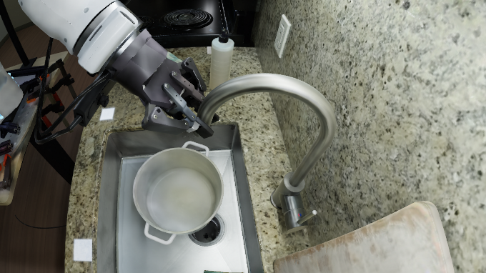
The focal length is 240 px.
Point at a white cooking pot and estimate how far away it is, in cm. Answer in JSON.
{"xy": [164, 195], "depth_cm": 69.8}
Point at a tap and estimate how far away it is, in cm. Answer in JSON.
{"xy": [272, 81], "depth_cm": 26.3}
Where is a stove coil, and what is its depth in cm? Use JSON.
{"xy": [187, 18], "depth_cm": 83.1}
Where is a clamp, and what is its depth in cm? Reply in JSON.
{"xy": [6, 181], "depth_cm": 40.8}
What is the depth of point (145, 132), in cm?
64.8
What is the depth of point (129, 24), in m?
0.17
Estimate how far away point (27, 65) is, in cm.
63.3
